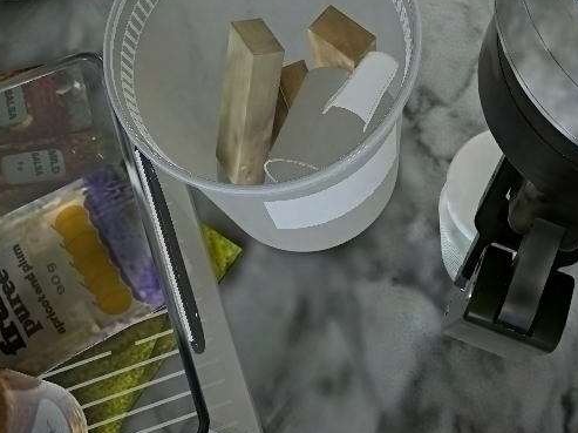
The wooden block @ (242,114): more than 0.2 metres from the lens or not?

yes

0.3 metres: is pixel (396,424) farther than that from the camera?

yes

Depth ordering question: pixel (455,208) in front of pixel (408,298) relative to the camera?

yes

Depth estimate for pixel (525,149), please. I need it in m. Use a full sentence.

The camera is separated from pixel (525,149) by 0.274 metres.

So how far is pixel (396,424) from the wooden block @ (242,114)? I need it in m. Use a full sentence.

The segment joining pixel (396,424) and the wooden block @ (242,114) has a length of 0.151 metres.

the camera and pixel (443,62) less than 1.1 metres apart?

yes

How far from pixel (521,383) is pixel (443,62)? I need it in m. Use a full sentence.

The actual distance between pixel (443,62) and pixel (521,383) is close to 0.157 metres.

